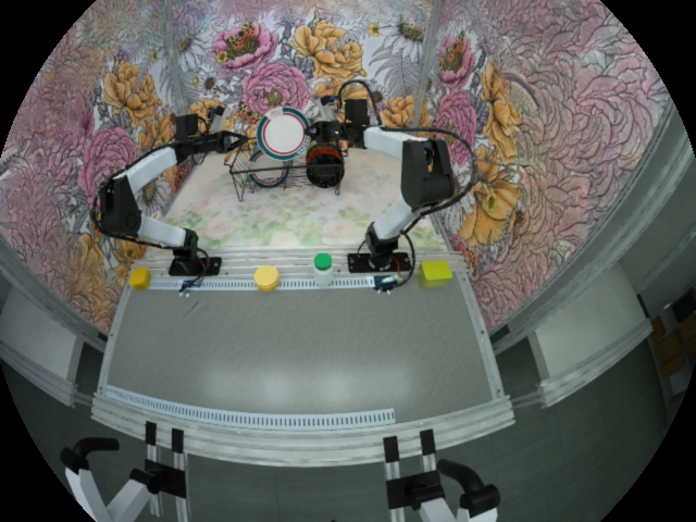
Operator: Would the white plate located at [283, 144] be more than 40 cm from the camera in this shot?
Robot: yep
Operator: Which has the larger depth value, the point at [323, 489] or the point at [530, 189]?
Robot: point at [323, 489]
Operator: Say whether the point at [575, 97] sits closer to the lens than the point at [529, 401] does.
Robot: yep
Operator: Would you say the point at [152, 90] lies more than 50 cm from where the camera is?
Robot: yep
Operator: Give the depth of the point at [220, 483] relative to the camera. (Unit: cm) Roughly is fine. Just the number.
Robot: 80
